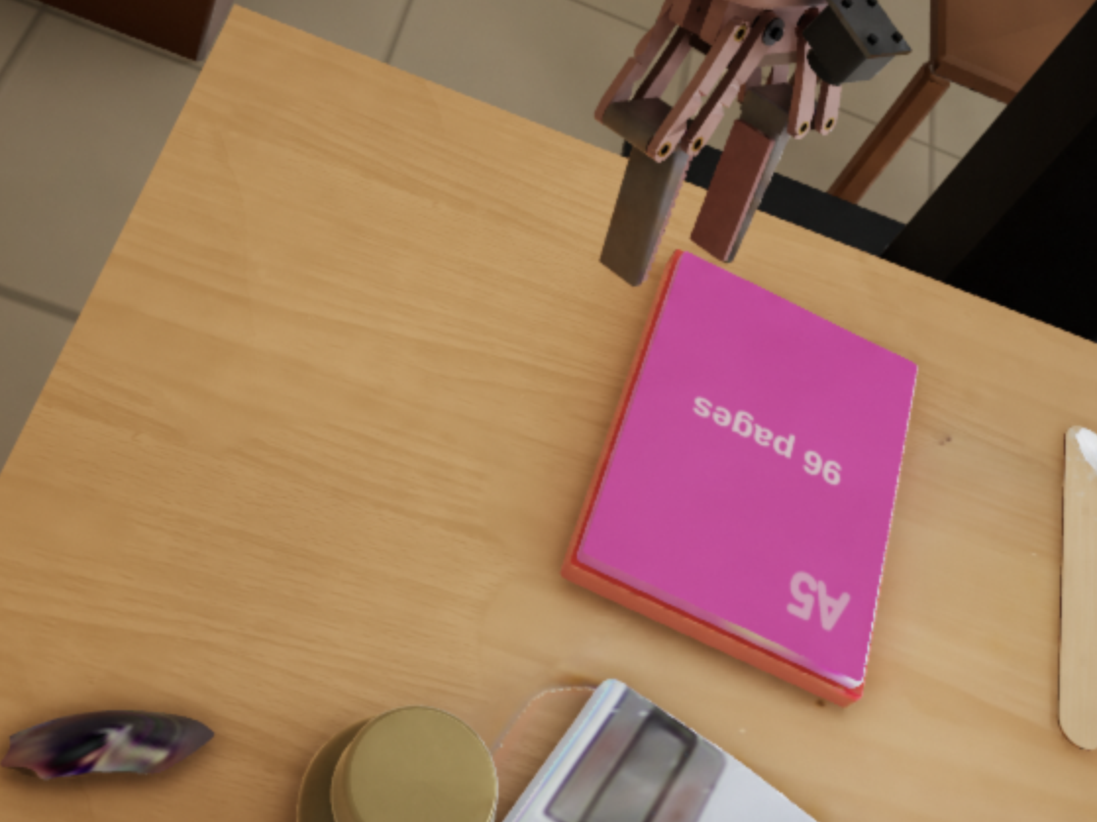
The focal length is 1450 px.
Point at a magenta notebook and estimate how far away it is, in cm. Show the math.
Pixel: (760, 454)
Endpoints: (623, 419), (892, 512)
Apparent span = sqrt((892 - 623)^2 + (512 - 419)^2) = 285 px
Actual span: about 14.7 cm
Depth = focal length * actual span / apparent span = 1450 * 14.7 / 285 = 74.8 cm
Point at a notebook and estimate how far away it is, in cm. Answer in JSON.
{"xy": [664, 613], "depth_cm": 66.4}
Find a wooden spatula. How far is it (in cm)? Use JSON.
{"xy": [1086, 460], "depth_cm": 82.8}
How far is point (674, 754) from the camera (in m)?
0.62
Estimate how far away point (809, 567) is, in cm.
69.3
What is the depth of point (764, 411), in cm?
73.9
